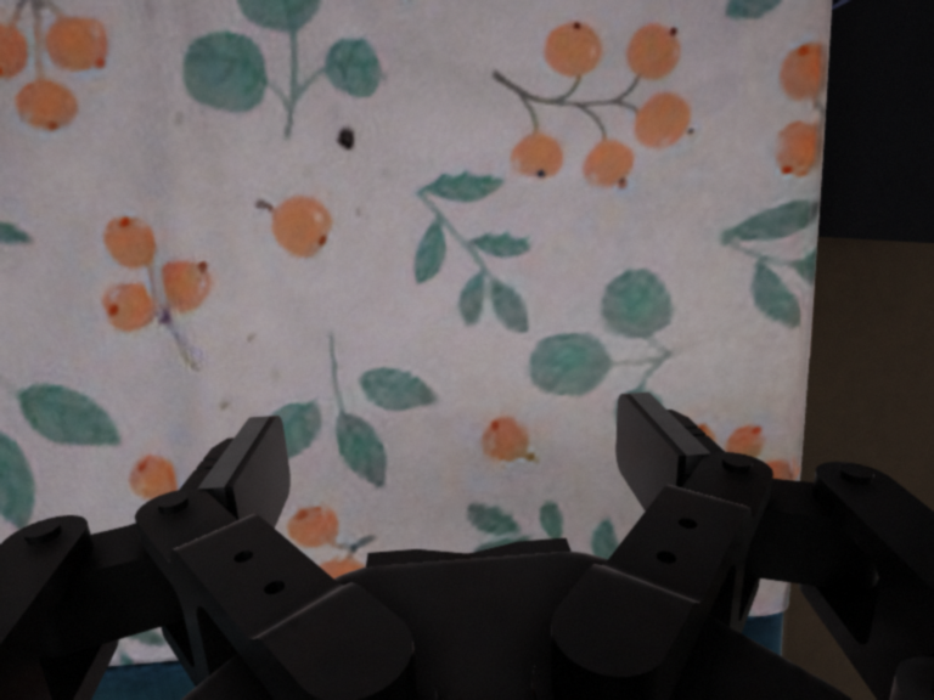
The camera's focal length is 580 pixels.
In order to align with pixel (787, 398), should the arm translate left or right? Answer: Right
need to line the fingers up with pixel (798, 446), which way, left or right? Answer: Right
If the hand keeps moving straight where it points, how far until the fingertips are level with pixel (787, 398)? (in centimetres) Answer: About 9.9 cm
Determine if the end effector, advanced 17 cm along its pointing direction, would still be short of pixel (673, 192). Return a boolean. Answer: False
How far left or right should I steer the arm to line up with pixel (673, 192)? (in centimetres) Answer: Right 9.8 cm
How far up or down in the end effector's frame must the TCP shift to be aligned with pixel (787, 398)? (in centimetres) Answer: Down 3.5 cm
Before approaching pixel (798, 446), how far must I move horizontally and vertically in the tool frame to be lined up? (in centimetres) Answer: Right 16.9 cm and down 5.9 cm
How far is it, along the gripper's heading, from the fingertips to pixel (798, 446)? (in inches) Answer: About 3.9 in
